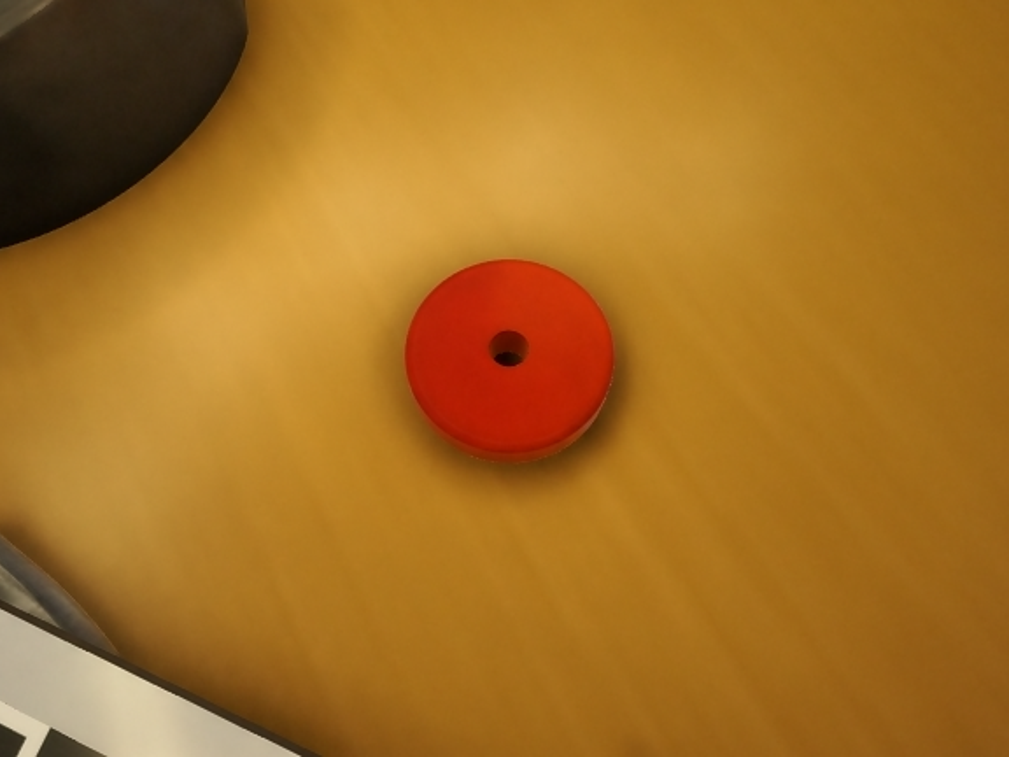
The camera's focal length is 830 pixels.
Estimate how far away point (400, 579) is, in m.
0.142
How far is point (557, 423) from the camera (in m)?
0.139
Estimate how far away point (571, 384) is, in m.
0.142
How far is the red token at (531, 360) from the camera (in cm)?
14.3
